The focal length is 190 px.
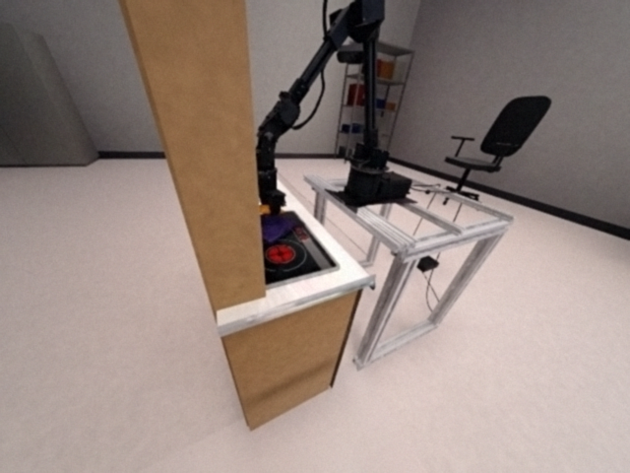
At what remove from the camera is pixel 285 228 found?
0.477 meters

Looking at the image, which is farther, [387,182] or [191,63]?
[387,182]

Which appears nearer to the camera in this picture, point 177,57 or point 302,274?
point 177,57

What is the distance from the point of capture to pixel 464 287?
2.463ft

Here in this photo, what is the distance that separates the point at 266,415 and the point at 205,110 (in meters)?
0.721

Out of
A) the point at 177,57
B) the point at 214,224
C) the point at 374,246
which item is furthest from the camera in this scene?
the point at 374,246

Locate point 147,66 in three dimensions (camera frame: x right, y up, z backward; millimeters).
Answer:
(-120, 122, -140)

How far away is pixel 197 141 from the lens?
17.5 centimetres

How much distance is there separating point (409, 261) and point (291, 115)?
1.280 ft

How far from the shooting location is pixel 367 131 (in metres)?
0.483

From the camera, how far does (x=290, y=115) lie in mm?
355

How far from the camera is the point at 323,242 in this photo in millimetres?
464

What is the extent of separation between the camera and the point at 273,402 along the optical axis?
0.522 metres

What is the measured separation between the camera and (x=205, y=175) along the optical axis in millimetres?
192

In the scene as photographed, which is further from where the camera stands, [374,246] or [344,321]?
[374,246]

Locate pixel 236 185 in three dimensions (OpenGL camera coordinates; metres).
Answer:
(-0.085, 0.055, -0.211)

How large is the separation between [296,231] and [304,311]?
200 millimetres

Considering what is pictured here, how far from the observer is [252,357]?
36.7cm

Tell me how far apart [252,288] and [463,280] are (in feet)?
2.563

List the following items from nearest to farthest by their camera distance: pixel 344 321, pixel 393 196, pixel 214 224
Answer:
pixel 214 224 < pixel 344 321 < pixel 393 196

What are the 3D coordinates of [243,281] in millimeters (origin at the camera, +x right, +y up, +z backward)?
(-103, -65, -281)

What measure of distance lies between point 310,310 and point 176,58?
1.201 ft

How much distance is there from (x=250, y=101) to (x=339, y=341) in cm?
52.0
